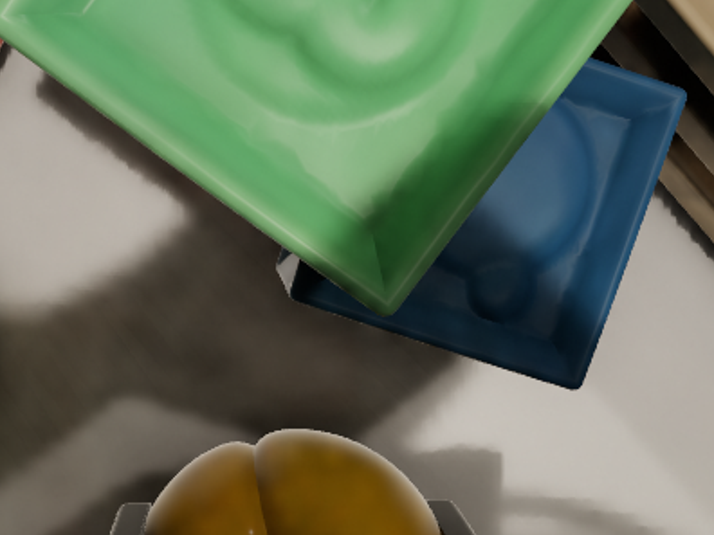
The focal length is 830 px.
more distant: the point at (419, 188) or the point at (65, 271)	The point at (65, 271).
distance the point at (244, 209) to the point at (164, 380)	11.7 cm.
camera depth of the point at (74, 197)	18.9 cm.
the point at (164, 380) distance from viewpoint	19.6 cm.
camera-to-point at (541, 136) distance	14.8 cm.
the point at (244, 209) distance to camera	8.9 cm.
